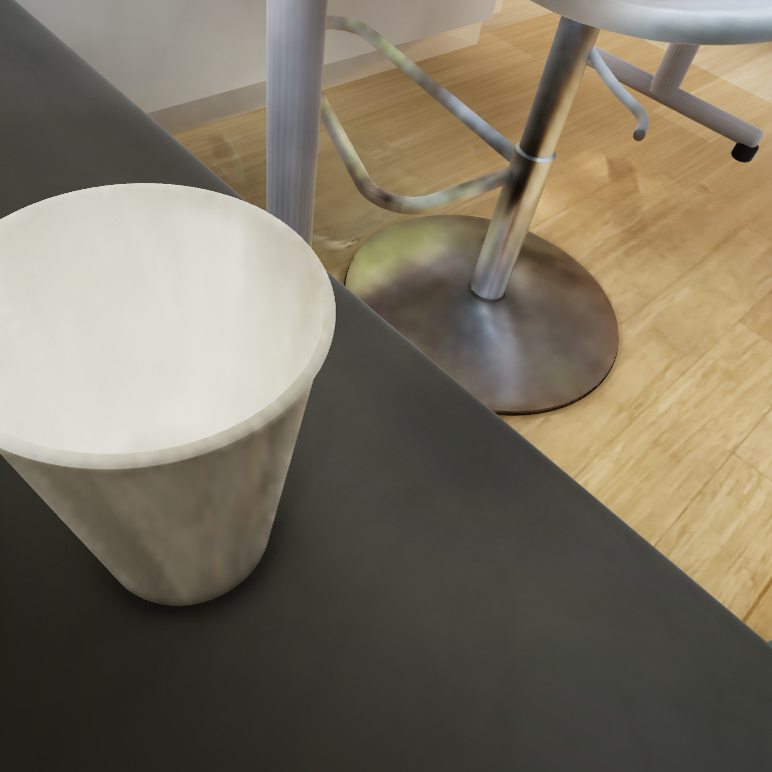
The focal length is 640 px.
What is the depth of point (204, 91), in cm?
124.7
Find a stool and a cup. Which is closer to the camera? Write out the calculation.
Stool: at (415, 272), depth ≈ 112.9 cm
Cup: at (199, 320), depth ≈ 20.2 cm
Depths: 20.2 < 112.9
Answer: cup
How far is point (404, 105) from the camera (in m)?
1.561
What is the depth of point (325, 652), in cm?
21.4
